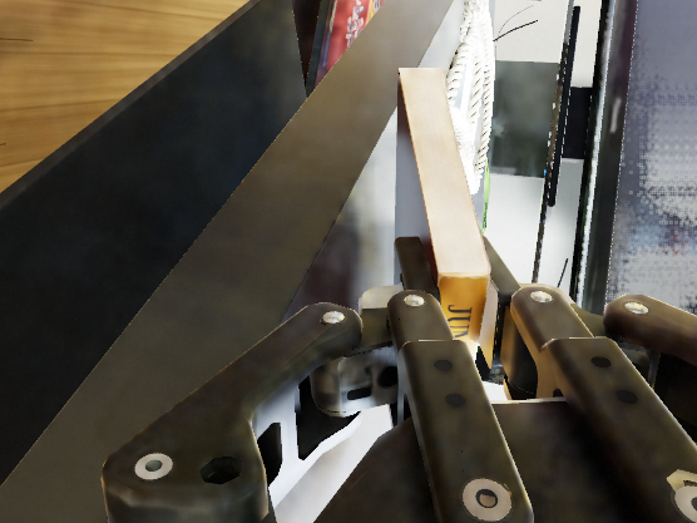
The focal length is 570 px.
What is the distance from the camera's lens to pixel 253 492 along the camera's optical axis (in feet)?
0.260

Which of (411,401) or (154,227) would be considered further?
(154,227)

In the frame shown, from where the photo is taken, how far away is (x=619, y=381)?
92 millimetres

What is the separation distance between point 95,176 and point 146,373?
0.281 metres

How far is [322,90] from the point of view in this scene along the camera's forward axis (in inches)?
12.04

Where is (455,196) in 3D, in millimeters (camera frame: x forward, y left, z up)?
(153, -29, 18)

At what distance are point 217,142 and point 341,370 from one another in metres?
0.477

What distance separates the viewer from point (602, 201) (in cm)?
116.4

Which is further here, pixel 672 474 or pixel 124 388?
pixel 124 388

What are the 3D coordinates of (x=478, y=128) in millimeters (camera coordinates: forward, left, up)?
(642, -147, 152)

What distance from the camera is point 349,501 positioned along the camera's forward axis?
80mm

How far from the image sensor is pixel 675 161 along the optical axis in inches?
44.34

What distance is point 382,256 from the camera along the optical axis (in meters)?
0.303

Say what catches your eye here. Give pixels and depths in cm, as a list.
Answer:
- white rope (474, 13): 42.7 cm

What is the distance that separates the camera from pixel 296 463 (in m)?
0.112

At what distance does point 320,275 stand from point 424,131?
69 mm

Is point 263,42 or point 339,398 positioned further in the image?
point 263,42
